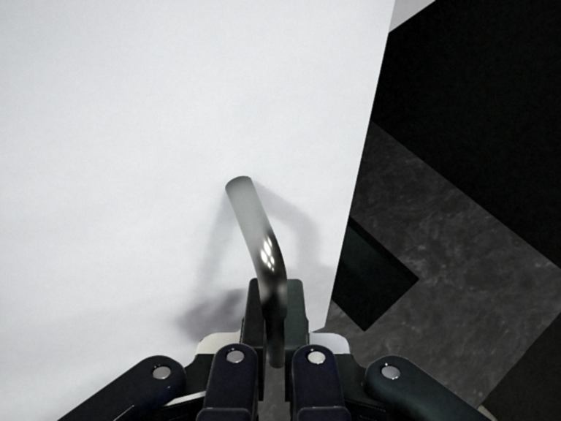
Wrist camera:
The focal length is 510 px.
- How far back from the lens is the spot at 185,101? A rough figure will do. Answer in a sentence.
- From the viewpoint of this photo, the spot at 185,101 is 10 centimeters away.
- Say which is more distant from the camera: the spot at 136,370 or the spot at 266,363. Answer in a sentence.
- Between the spot at 136,370 and the spot at 266,363, the more distant from the lens is the spot at 266,363.
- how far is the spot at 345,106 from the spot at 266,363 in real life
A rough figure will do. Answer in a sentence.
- The Euclidean distance from the spot at 266,363 to the spot at 345,106 measures 66 centimeters.
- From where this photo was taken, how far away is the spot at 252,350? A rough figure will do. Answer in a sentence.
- The estimated depth of the spot at 252,350 from the camera is 14 centimeters.
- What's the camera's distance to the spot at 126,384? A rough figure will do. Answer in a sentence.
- In camera coordinates, the spot at 126,384 has a depth of 13 centimeters.
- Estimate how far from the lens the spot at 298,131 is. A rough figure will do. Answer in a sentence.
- The spot at 298,131 has a depth from the camera of 13 centimeters.
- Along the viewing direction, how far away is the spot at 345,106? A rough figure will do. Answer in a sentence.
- The depth of the spot at 345,106 is 13 centimeters.
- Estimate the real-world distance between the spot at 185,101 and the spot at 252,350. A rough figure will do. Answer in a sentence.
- The distance of the spot at 185,101 from the spot at 252,350 is about 7 centimeters.
